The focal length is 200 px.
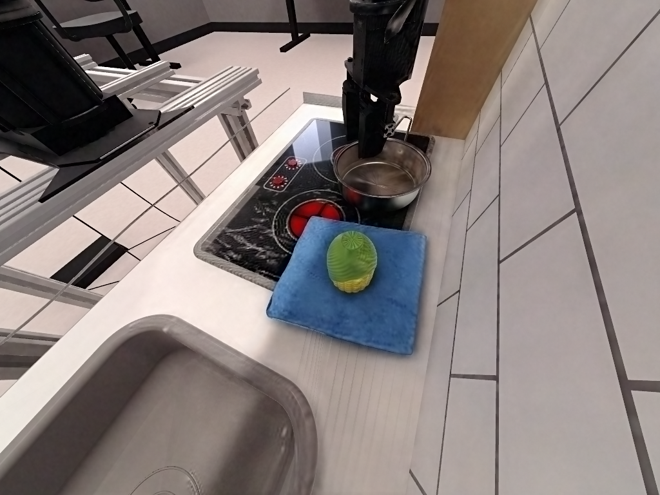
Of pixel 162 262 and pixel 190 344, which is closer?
pixel 190 344

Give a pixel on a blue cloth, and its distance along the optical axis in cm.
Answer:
(300, 297), 15.4 cm

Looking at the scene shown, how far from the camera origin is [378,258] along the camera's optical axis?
167mm

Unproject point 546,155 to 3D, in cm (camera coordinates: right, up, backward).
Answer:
(9.3, 4.0, -8.4)

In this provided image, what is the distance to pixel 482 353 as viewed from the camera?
8.1 centimetres

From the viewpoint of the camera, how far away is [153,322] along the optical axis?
0.506 ft

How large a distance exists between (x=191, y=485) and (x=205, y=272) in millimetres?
160

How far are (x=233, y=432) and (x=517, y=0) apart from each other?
17.23 inches

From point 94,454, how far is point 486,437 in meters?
0.270

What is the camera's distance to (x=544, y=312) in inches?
2.34

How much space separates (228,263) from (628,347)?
8.25 inches

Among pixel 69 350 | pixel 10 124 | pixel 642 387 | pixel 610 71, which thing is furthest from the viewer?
pixel 10 124

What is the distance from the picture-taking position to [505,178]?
113 millimetres

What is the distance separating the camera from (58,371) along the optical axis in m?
0.147

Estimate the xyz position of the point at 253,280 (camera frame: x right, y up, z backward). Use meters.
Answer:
(-0.067, -0.029, -0.171)

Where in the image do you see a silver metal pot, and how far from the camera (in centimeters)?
(385,180), 22.6 centimeters

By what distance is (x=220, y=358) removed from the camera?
0.452 ft

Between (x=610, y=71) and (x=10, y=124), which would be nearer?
(x=610, y=71)

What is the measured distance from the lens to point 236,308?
0.163m
